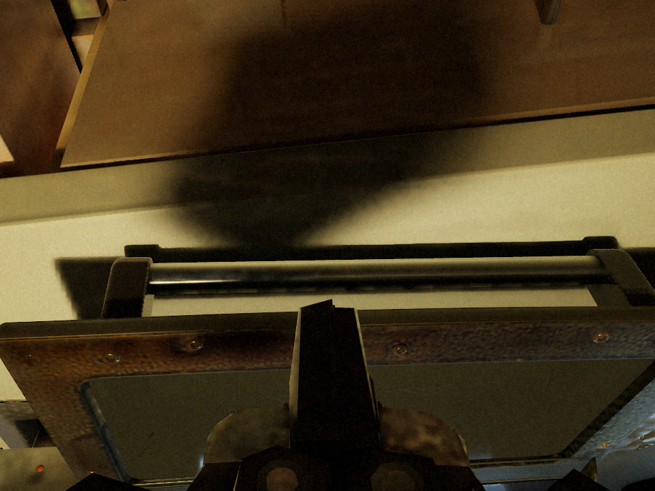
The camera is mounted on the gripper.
tell me up or down in the wrist image to point at point (x=316, y=41)
Format: JSON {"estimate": "up"}
How much reach is still needed along the approach axis to get level with point (x=316, y=41) in meters? Format: JSON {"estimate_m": 0.305}
Along the tool's pointing axis, how far past the tip is point (x=647, y=120) in meters? Format: JSON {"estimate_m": 0.201}
how much up/down does the arm need to go, in the gripper's own frame, to face point (x=647, y=120) straight on
(in meters) Format: JSON Use signs: + is up. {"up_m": 0.002}
What's the depth to point (x=406, y=287) in meters? Format: JSON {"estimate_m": 0.283}
quick check: point (x=647, y=120) left or right of the tool tip
Format: JSON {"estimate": "right"}
How far to the side of the end effector does point (x=406, y=287) lie in meters? Format: JSON Positive means left. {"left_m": -0.048}
